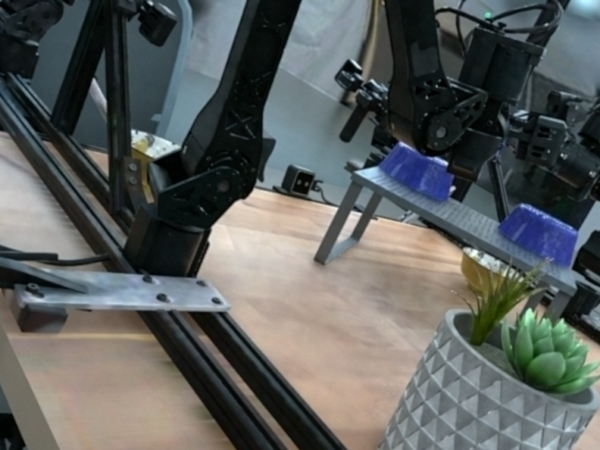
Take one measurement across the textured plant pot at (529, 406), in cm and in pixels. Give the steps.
Physical span: about 12.6 cm
Edge pixels: (426, 348), (588, 424)
Span in the image = sqrt((588 - 426)^2 + (424 - 348)^2) = 179 px
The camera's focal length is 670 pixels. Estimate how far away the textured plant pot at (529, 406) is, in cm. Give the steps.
Distance = focal length * physical span / span in the image = 670 * 12.6 / 179 = 47.2 cm
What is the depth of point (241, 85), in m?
0.571
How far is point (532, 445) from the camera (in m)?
0.463
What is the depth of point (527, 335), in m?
0.459
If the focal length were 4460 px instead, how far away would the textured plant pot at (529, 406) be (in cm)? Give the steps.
Distance = focal length * physical span / span in the image = 4460 * 12.6 / 179 = 313.9 cm
